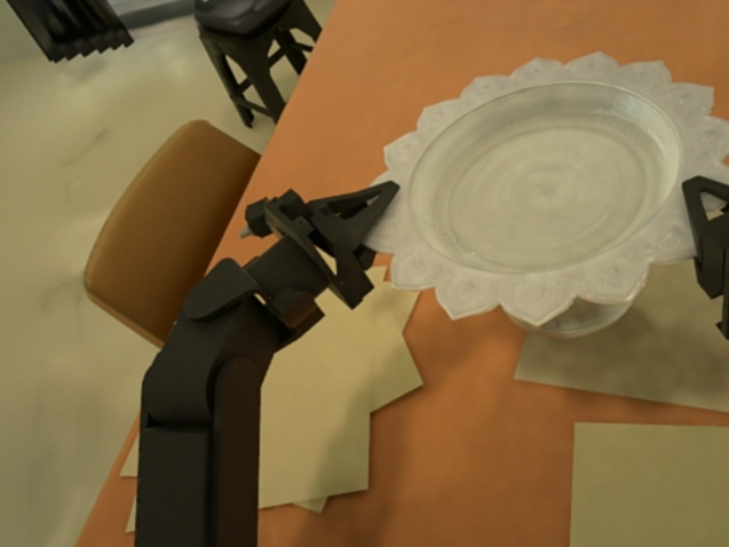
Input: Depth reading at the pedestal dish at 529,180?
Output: 53.4 cm from the camera.
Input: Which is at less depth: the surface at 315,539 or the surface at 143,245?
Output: The surface at 315,539 is nearer.
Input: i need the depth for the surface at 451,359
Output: The camera is 67.9 cm from the surface at 451,359.
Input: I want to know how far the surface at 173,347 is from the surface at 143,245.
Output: Looks like 54.1 cm.
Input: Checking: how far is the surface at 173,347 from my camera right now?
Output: Looks like 49.0 cm.
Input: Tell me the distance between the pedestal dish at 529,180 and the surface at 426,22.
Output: Looks like 73.4 cm.
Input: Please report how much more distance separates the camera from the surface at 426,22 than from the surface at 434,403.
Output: The gap is 49.9 cm.
